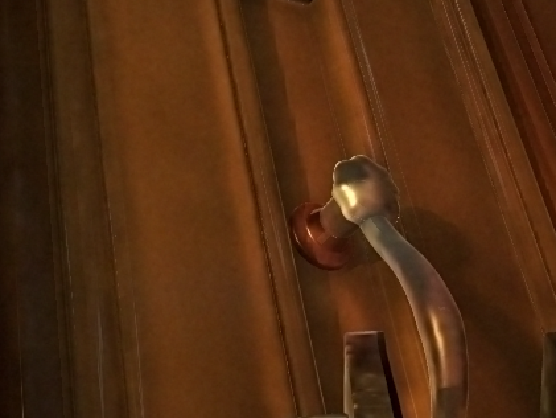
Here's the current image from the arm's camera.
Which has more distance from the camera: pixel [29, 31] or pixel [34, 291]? pixel [29, 31]
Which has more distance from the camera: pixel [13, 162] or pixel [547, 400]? pixel [13, 162]
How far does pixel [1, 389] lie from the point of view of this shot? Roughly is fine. 0.18 m
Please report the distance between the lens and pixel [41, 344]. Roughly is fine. 0.18 m
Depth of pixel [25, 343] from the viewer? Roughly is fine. 0.18 m
